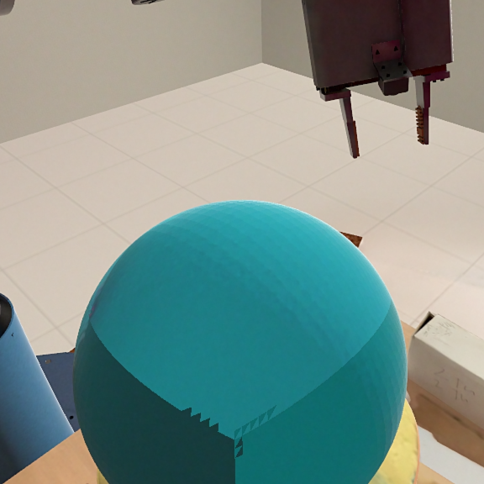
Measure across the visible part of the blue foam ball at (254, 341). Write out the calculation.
True span ≈ 7.1 cm
Edge pixels: (76, 341), (404, 341)
Span in pixels = 404 - 76 = 328 px
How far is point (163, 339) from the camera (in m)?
0.092
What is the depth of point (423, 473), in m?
0.173
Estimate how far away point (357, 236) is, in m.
1.935
